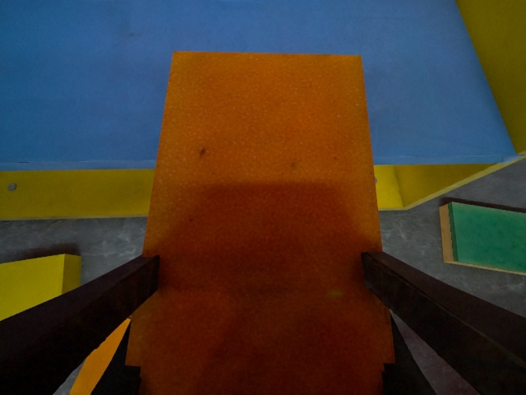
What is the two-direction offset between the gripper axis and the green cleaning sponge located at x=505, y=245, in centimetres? right: 27.1 and down: 11.4
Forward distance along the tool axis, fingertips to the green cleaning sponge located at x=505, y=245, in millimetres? 154
